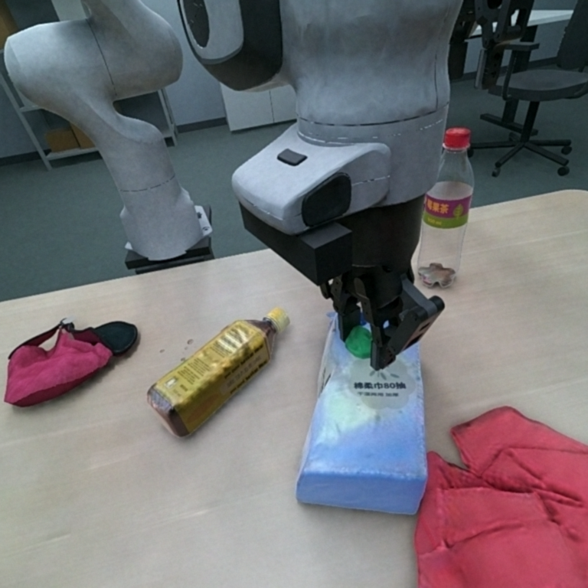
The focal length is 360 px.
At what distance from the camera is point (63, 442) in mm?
448

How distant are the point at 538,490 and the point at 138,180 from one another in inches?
27.52

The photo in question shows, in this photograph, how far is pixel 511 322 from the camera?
0.516m

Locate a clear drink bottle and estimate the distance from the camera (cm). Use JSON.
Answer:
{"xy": [449, 235], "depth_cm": 52.1}

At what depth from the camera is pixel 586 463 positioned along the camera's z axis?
348mm

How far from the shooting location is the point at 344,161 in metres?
0.186

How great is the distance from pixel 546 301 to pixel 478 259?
13.1 cm

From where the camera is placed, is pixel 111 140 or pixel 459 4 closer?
pixel 459 4

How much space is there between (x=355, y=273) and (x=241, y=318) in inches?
13.01

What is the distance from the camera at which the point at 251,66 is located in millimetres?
207

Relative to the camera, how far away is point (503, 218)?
729mm

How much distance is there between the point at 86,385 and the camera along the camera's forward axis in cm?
51.6

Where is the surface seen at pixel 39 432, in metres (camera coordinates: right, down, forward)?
(-0.324, 0.177, 0.464)

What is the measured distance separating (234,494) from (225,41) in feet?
1.284

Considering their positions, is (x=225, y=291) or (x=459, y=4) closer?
(x=459, y=4)

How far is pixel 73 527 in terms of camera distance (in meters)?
0.371

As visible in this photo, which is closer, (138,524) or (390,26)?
(390,26)

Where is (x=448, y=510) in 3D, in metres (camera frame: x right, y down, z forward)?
(0.139, 0.195, 0.328)
